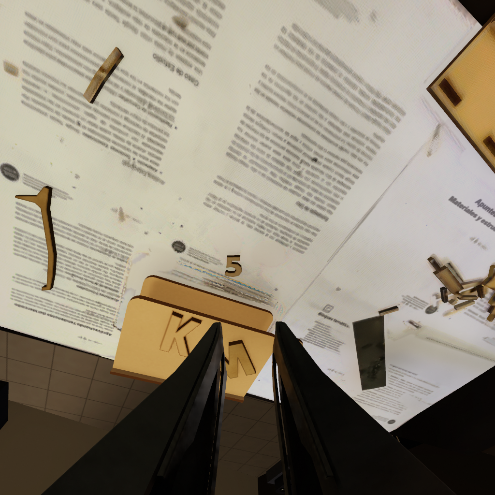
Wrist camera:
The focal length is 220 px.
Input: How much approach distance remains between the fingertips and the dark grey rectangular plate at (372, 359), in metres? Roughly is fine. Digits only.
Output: 0.06
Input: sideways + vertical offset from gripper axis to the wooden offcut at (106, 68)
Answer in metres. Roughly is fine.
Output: 0.06 to the left, 0.11 up
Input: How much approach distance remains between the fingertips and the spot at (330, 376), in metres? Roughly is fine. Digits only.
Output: 0.06
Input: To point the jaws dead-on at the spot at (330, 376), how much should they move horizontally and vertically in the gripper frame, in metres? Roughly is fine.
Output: 0.08 to the right, 0.12 down
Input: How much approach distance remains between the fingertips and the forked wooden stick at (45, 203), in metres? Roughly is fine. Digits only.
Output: 0.05
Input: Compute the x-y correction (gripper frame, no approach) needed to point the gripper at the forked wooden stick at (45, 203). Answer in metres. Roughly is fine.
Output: 0.12 to the left, 0.05 up
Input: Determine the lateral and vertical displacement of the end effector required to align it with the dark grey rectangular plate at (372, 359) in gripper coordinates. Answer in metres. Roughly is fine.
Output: 0.11 to the right, 0.10 down
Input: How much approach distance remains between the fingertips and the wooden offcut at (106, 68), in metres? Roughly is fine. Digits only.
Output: 0.05
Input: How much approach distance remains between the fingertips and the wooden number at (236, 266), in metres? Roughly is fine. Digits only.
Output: 0.06
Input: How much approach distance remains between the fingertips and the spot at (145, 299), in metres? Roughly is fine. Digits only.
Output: 0.03
